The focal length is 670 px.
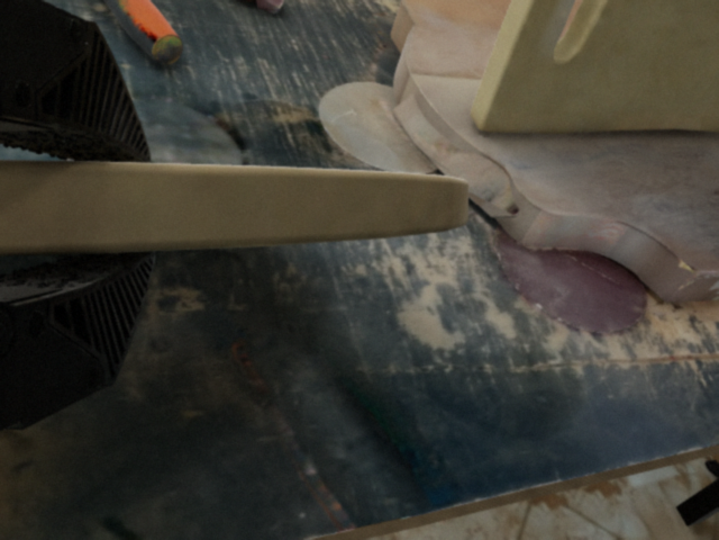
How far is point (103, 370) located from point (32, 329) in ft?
0.103

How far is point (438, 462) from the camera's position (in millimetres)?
378

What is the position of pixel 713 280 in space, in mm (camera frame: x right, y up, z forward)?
(273, -8, 517)

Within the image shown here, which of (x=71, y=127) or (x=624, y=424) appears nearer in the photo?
(x=71, y=127)

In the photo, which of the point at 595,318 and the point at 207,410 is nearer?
the point at 207,410

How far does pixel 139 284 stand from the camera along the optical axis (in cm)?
18.0

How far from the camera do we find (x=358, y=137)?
0.559 meters

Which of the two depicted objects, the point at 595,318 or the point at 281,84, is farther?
the point at 281,84

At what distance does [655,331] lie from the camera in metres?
0.502

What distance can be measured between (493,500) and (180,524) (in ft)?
0.564

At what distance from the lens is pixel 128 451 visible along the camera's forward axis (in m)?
0.334

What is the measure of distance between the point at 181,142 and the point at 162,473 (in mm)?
259

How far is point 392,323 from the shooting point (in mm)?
437

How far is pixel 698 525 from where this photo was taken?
1.669 metres

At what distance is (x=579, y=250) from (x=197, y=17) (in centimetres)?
40.0

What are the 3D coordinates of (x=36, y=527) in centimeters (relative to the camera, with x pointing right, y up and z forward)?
(-14.5, -11.5, 30.1)

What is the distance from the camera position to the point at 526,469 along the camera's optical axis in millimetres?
391
